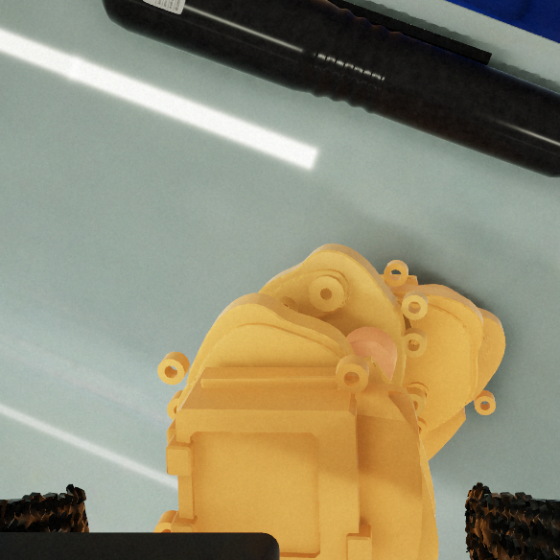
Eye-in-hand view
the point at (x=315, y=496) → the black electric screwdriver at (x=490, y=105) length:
15 centimetres
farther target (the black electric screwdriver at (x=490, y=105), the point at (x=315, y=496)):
The black electric screwdriver at (x=490, y=105)
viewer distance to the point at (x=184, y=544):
10 centimetres
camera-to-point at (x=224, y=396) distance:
20 centimetres
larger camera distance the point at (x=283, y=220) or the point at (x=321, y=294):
The point at (x=283, y=220)
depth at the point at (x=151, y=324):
36 centimetres
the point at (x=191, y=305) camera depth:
35 centimetres
